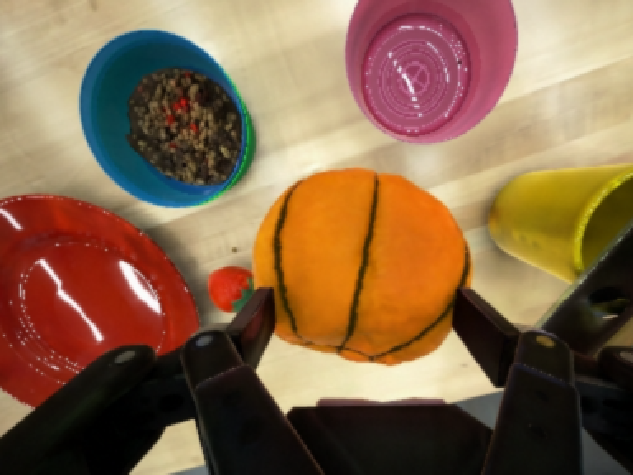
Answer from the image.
With respect to the gripper tips, the lateral displacement of the blue bowl at (104,104) is 193 mm left.
To grasp point (393,391), the jaws have to slide right.
From the viewpoint of this photo, the blue bowl at (104,104) is 187 mm away.
To be level with point (538,291), the gripper must still advance 118 mm.
The lateral offset of point (538,291) from the gripper fingertips is 196 mm right.
Along the gripper's pointing direction, point (393,391) lies ahead of the fingertips by 118 mm.
